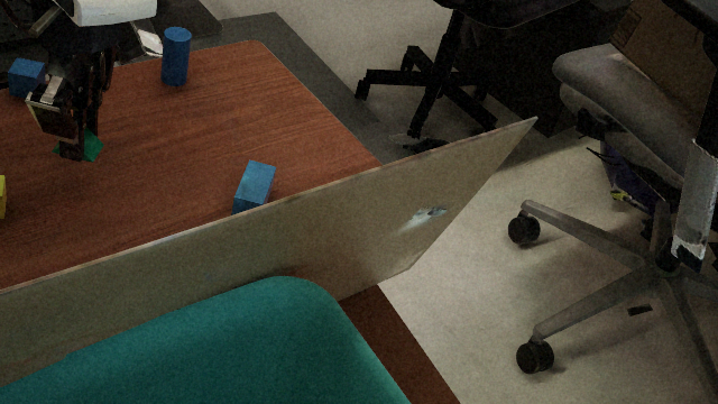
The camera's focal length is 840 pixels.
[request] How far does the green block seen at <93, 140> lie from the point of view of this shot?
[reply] Roughly 80.1cm
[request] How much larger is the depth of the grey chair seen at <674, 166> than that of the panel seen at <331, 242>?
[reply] Roughly 68.9cm
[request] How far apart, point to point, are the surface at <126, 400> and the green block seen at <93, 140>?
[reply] Roughly 24.8cm
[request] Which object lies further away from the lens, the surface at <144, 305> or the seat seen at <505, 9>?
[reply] The seat seen at <505, 9>
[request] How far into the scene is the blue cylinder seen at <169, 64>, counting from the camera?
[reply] Roughly 94.1cm
